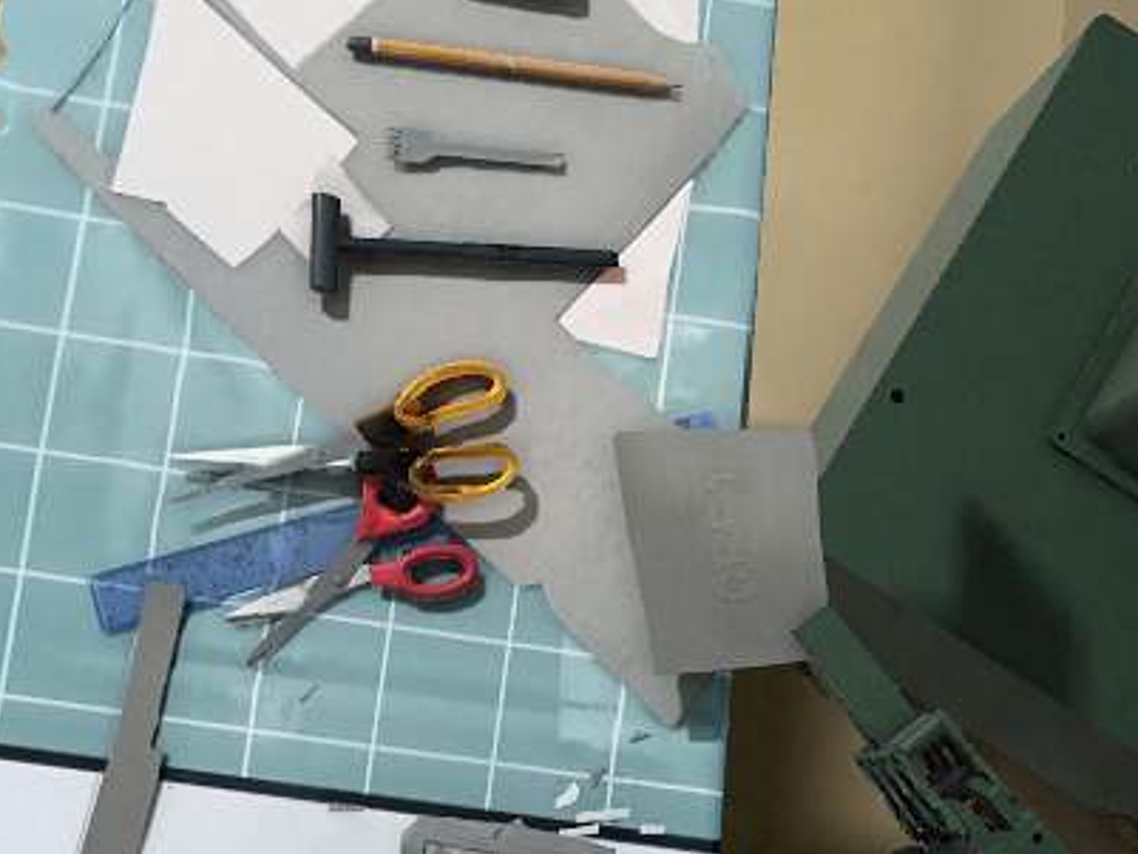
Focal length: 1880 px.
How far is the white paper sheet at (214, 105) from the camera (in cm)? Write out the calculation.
Real span ≈ 10.0 cm
Endpoints: (133, 195), (260, 56)
Apparent span = √((260 - 133)² + (195 - 56)²) = 188 px
Distance = focal length · real span / apparent span = 1880 · 10.0 / 188 = 100.0 cm
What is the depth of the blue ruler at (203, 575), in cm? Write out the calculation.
Real span ≈ 13.5 cm
Endpoints: (94, 606), (357, 534)
Apparent span = √((357 - 94)² + (606 - 534)²) = 273 px
Distance = focal length · real span / apparent span = 1880 · 13.5 / 273 = 93.0 cm
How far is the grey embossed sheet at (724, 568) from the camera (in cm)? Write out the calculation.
Real span ≈ 12.2 cm
Endpoints: (713, 428), (733, 669)
Apparent span = √((733 - 713)² + (669 - 428)²) = 242 px
Distance = focal length · real span / apparent span = 1880 · 12.2 / 242 = 94.8 cm
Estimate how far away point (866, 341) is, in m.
1.777
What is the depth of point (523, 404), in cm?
97.4
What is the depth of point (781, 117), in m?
1.899
